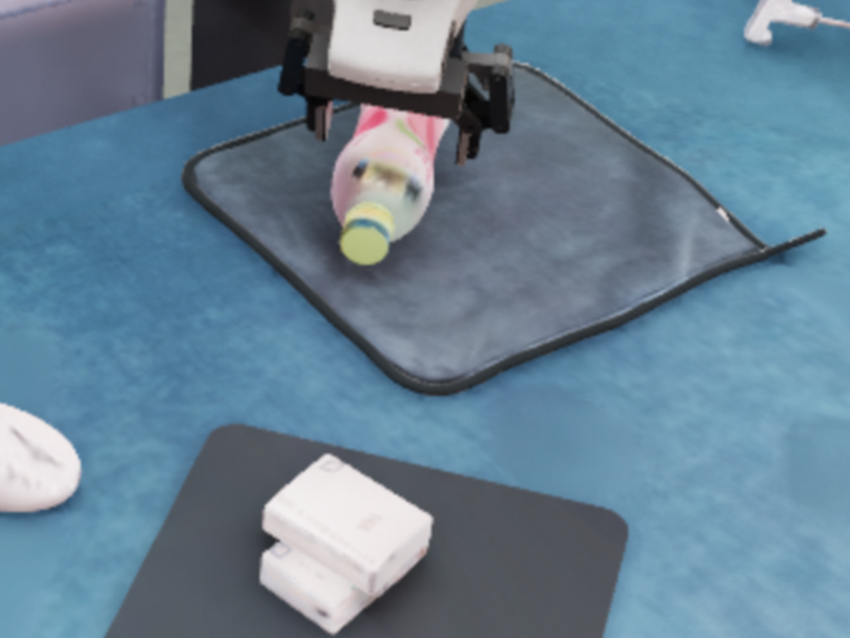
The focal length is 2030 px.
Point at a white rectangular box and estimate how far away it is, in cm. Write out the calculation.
Location: (377, 551)
Edges: (288, 486), (408, 560)
Apparent span = √((408 − 288)² + (560 − 486)²) = 141 px
Physical span ≈ 7.5 cm
Distance = focal length × physical span / apparent span = 2030 × 7.5 / 141 = 108.0 cm
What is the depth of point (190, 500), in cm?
110.4
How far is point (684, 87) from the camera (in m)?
1.530
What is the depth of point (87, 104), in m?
1.565
